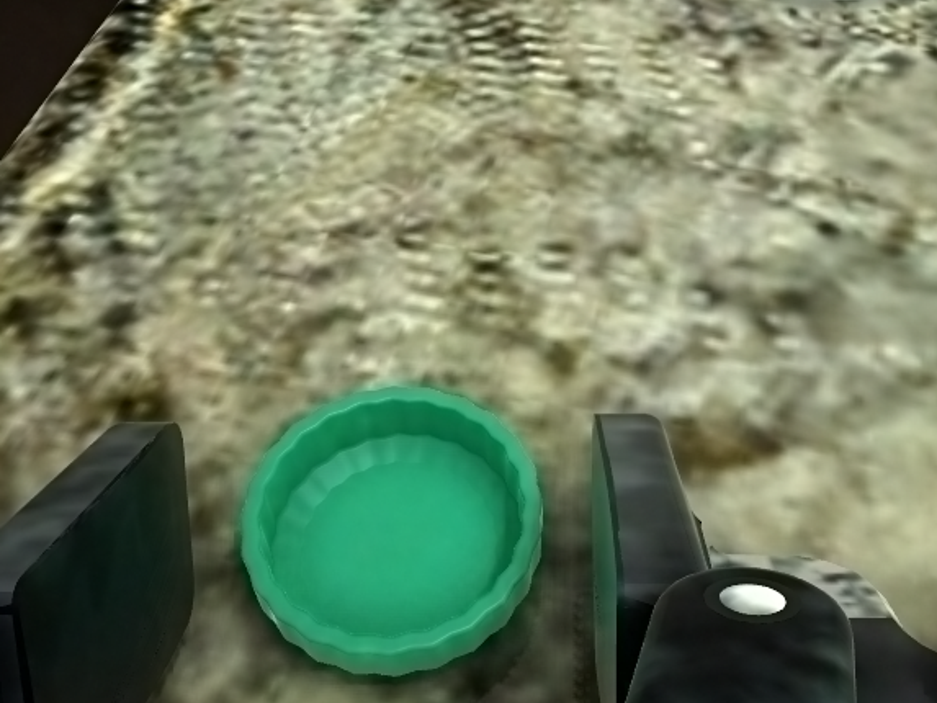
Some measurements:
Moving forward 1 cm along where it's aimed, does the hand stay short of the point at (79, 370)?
yes
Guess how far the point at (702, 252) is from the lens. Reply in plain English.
Looks like 15.3 cm.
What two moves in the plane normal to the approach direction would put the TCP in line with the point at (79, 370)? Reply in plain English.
Roughly 4.3 cm to the left and 0.7 cm up.
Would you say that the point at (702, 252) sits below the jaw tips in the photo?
No.
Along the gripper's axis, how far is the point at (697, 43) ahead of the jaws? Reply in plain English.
About 8.1 cm.
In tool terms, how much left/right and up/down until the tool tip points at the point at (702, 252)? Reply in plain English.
The move is 3.8 cm to the right and 1.9 cm up.
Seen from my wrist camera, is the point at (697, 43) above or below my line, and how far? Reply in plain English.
The point at (697, 43) is 4.7 cm up.
